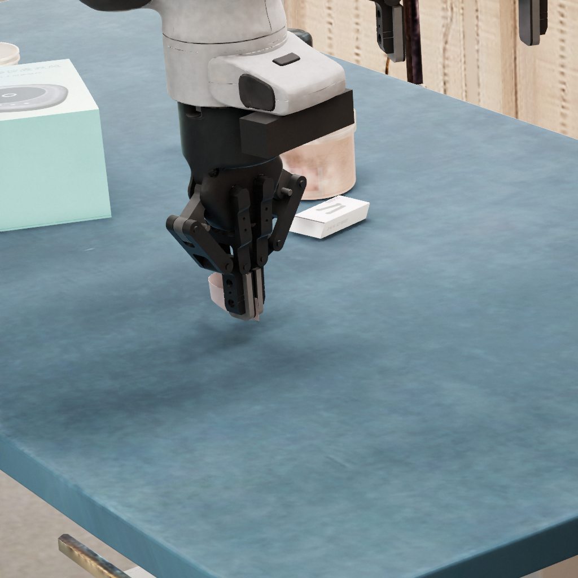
> Estimate depth: the small white box at (306, 224).
A) 2.7 feet
B) 6.3 feet
C) 4.2 feet
B
> Estimate depth: the surface at (576, 49).
A) 15.2 feet
B) 5.7 feet
C) 9.3 feet
D) 24.8 feet
C
> Estimate depth: the surface at (498, 83).
A) 9.7 feet
B) 5.2 feet
A
> Estimate depth: the surface at (564, 104).
A) 9.4 feet
B) 13.6 feet
C) 19.6 feet
A
> Estimate depth: the surface at (301, 184).
A) 5.7 feet
B) 3.9 feet
A
> Estimate depth: the surface at (559, 42).
A) 4.5 feet
B) 9.3 feet
C) 19.4 feet
D) 2.2 feet
B
> i need the depth for the surface at (555, 79)
A) 19.7 feet
B) 9.4 feet
B
> Now find how far the surface at (576, 49) is from the small white box at (306, 224).
A) 3.2 feet
B) 1.2 feet
C) 2.0 feet
D) 0.7 feet
A
